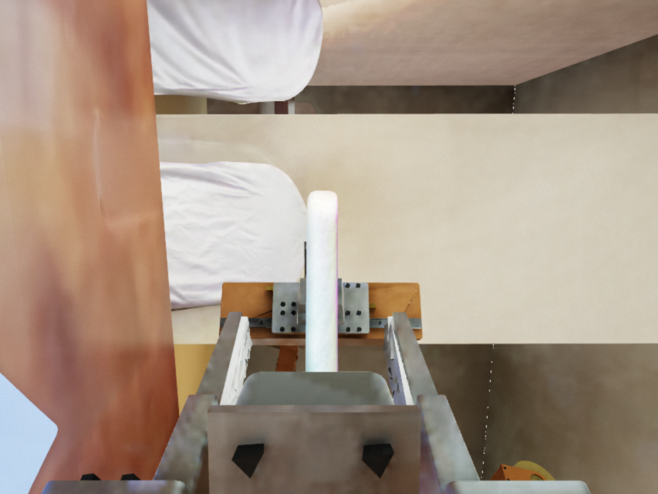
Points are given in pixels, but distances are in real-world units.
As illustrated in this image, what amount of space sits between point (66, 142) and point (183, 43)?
38.84 inches

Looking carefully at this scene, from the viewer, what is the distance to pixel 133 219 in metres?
0.491

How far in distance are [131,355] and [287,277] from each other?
751mm

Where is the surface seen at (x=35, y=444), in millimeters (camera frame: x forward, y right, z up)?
(310, -211, -141)

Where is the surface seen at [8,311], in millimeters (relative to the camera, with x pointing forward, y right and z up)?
(291, -217, -43)

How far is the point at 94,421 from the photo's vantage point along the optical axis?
1.325 feet

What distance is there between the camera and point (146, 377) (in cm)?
52.6

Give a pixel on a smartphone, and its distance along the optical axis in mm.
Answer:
[328, 237], 144 mm

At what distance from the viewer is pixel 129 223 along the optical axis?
48.1 cm

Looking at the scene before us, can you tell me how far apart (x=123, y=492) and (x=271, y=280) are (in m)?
1.146

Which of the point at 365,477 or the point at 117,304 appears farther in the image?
the point at 117,304

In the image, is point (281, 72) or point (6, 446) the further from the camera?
point (281, 72)

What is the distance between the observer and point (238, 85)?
1.251 metres

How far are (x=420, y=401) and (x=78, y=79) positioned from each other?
404 mm

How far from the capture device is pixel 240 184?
1174 millimetres

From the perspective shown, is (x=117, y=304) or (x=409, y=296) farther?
(x=117, y=304)

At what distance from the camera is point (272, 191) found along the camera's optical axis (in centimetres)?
118.9

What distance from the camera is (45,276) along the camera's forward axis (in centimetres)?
33.2
